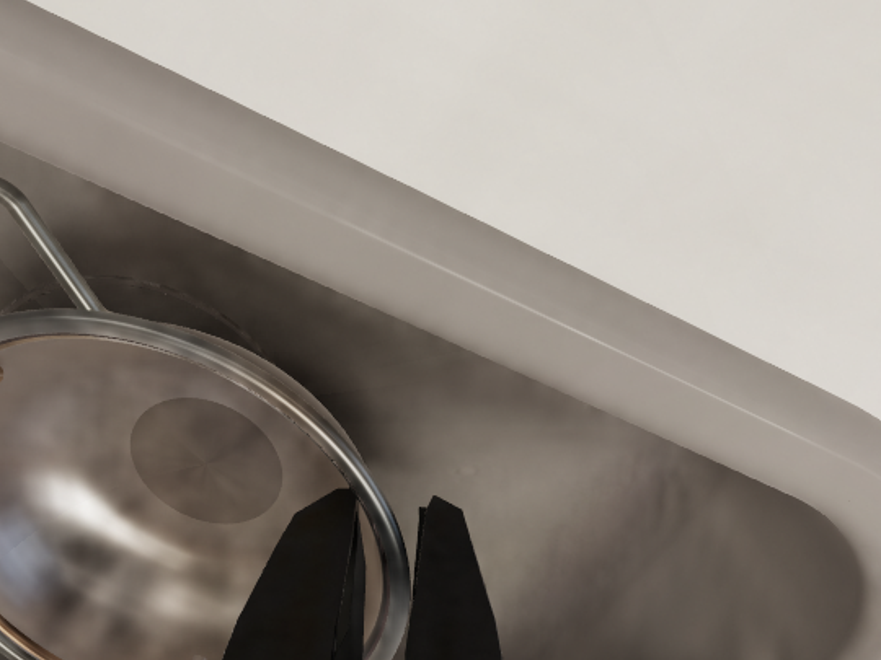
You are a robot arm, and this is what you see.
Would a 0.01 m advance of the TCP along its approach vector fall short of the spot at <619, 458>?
Yes.
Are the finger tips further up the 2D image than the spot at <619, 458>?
No.
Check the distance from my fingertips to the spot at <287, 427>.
Looks like 0.032 m.
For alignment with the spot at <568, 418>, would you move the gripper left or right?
It's right for the spot at <568, 418>.
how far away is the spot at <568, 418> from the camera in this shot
Around 0.174 m.
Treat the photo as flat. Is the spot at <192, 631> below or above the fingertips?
The spot at <192, 631> appears below the fingertips in the photo.
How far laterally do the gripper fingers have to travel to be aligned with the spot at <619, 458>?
Probably 0.047 m to the right.
